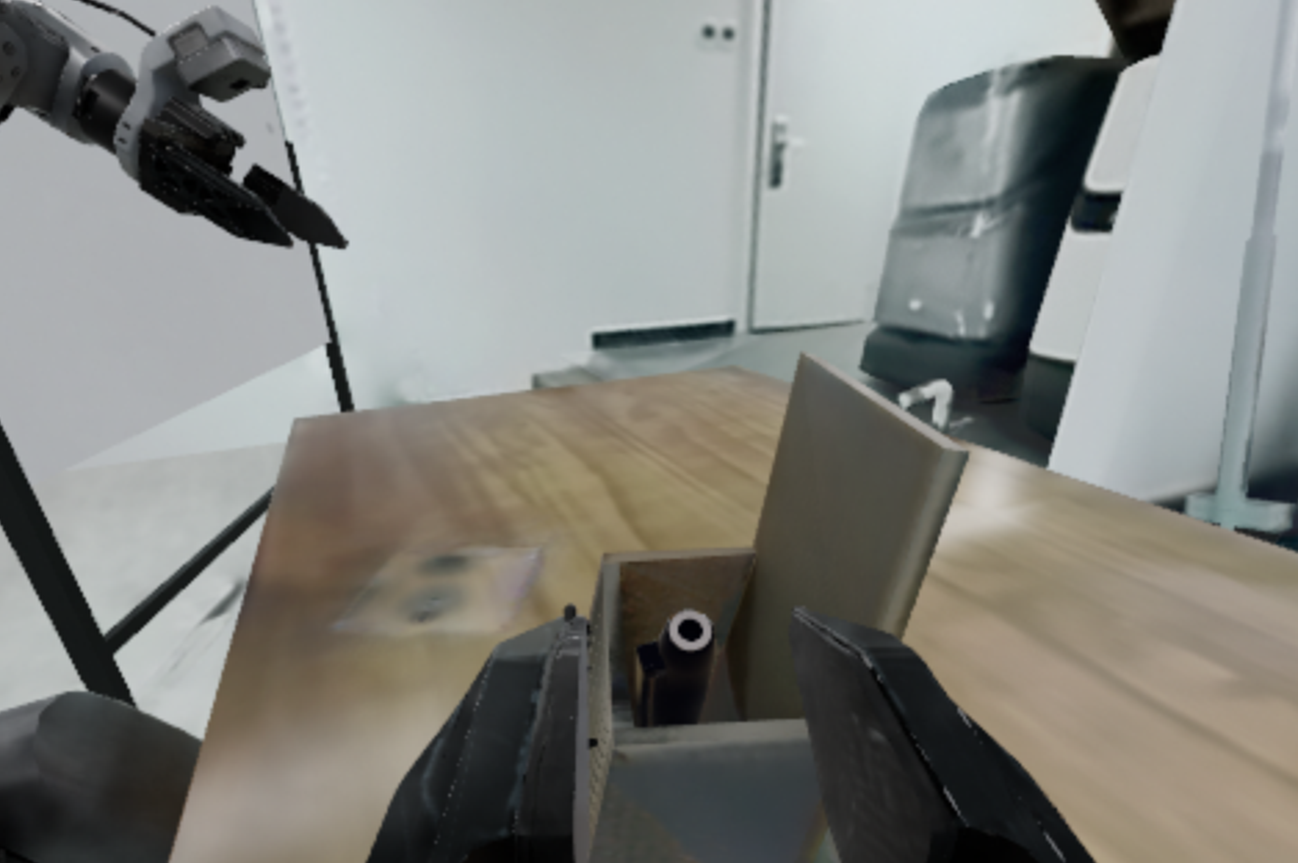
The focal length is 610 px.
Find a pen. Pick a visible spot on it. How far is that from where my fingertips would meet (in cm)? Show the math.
Where the fingertips would meet: at (684, 624), depth ~ 10.5 cm
Pen: at (684, 670), depth ~ 10.3 cm
Forward = object depth - fingertip depth = 10.3 - 10.5 = -0.2 cm
Right of the fingertips ~ 0.0 cm
Down from the fingertips ~ 0.8 cm
Total distance = sqrt(forward**2 + right**2 + down**2) = sqrt((-0.2)**2 + 0.0**2 + 0.8**2) = 0.8 cm
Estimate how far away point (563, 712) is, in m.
0.064
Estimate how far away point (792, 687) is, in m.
0.150
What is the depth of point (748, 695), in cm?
17.9
